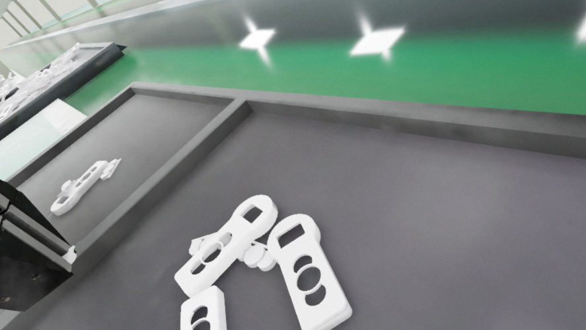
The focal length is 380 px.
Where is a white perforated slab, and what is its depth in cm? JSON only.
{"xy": [239, 239], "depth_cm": 18.1}
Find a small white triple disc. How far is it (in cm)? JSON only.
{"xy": [261, 258], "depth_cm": 17.5}
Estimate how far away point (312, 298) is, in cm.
15.0
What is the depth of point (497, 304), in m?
0.119
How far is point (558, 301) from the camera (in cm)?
11.2
